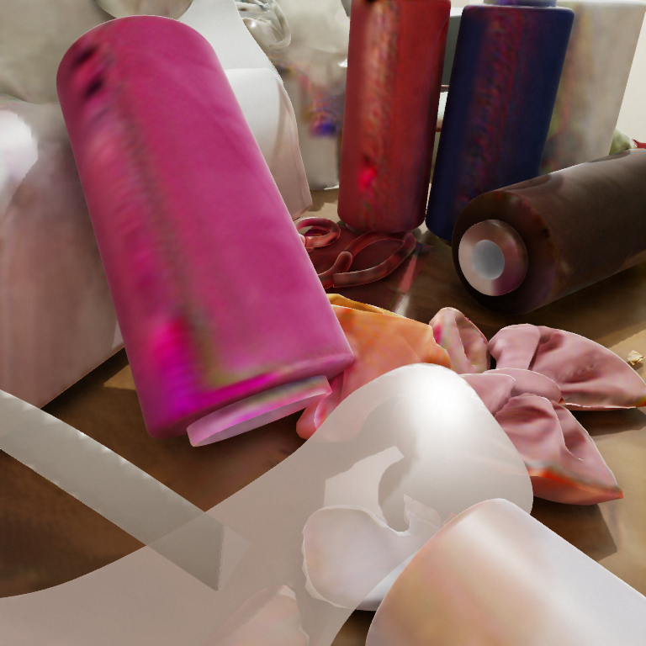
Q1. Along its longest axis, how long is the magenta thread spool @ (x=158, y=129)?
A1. ~11.1 centimetres

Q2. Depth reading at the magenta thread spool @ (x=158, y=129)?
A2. ~12.7 centimetres

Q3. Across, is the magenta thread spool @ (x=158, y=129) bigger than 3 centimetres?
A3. Yep

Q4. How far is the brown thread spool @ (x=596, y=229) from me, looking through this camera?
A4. ~19.6 centimetres

